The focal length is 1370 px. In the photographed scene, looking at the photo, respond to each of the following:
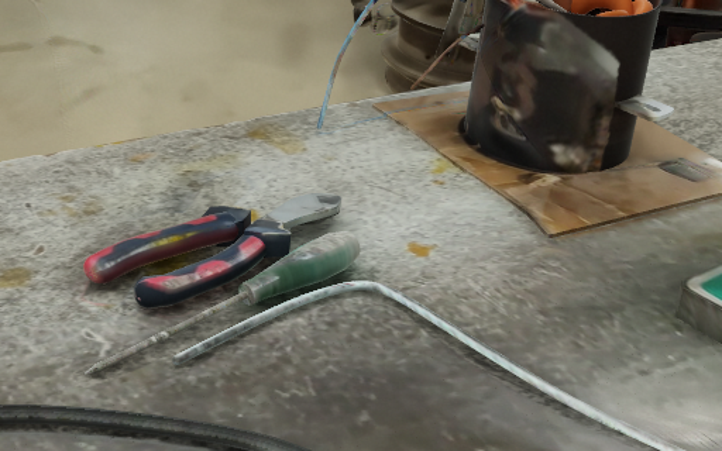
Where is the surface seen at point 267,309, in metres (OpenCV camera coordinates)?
(-0.052, 0.047, 0.763)

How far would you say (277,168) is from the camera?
3.031 feet

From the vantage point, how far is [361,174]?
92.9 centimetres

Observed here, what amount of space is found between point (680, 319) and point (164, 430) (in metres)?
0.321

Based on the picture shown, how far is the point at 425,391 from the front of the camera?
0.708m

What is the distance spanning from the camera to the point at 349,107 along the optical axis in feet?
3.375

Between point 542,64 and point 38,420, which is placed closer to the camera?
point 38,420

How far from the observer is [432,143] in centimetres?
97.9

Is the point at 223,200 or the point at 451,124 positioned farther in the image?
the point at 451,124

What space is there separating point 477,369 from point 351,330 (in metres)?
0.073

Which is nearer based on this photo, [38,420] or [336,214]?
[38,420]

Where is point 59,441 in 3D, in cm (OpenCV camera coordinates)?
(-14.1, 10.2, 64.1)

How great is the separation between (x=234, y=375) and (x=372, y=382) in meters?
0.072

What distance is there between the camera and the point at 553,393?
0.705 m

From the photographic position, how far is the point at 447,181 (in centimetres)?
93.3

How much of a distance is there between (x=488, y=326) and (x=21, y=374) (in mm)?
258

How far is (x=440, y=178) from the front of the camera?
93.6cm
